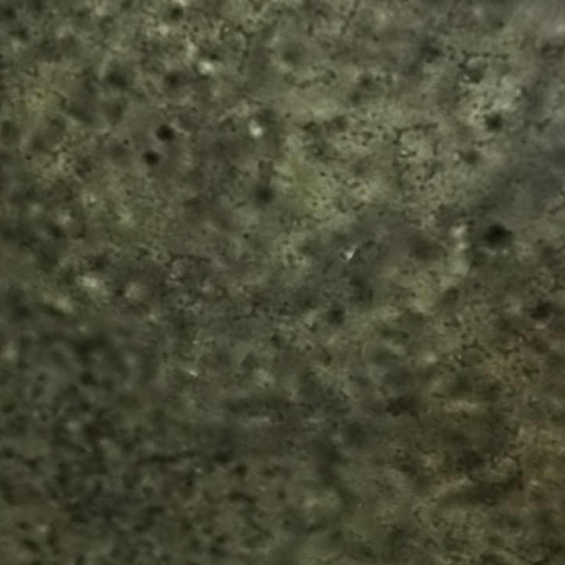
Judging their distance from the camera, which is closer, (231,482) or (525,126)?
(525,126)

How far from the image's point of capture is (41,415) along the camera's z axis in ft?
2.845

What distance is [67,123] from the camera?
80.8 centimetres

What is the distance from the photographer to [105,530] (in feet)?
2.912

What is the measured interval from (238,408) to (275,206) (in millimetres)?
90

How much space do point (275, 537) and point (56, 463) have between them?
0.312 ft

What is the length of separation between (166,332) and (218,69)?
11.3cm

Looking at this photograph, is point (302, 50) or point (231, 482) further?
point (231, 482)

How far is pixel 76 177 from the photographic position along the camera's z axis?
81.7 cm

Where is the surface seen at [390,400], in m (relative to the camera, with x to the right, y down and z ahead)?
(0.043, 0.046, 0.839)

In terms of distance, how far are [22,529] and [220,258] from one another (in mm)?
158

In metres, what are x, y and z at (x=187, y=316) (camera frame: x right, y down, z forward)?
(-0.037, 0.013, 0.836)

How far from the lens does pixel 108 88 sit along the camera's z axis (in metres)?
0.799

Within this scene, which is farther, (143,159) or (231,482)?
(231,482)

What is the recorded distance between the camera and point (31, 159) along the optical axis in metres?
0.817

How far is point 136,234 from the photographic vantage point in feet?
2.704

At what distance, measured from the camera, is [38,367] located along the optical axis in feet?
2.813

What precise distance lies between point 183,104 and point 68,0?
0.057 meters

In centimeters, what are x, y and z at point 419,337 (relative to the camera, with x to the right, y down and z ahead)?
(5.3, 2.1, 82.4)

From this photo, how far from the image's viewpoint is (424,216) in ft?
2.629
